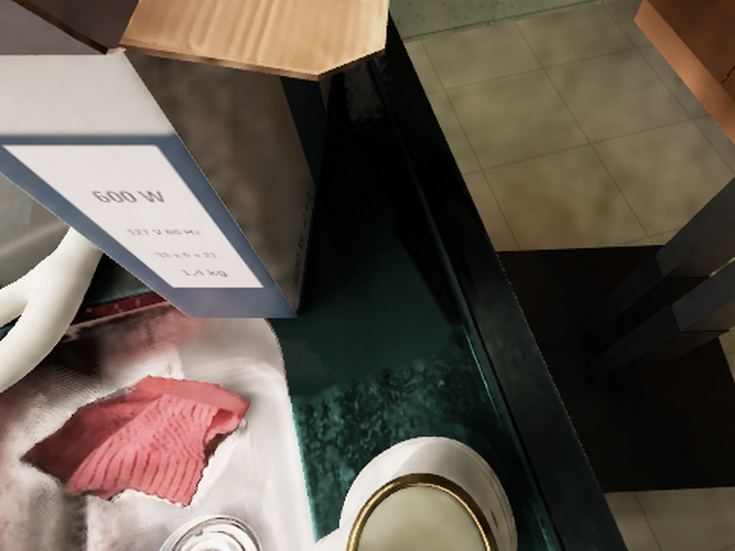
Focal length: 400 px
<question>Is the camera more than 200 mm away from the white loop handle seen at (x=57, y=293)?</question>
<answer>Yes.</answer>
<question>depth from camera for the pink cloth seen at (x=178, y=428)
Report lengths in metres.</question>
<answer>About 0.419 m.</answer>
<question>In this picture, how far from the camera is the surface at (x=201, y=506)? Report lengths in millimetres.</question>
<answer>The depth is 408 mm.</answer>
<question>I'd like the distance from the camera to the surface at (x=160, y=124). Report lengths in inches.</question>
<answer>I'd estimate 6.5 in.</answer>
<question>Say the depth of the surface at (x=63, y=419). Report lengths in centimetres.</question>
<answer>Looks like 44.5 cm.</answer>
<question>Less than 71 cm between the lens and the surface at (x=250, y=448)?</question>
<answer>Yes.</answer>
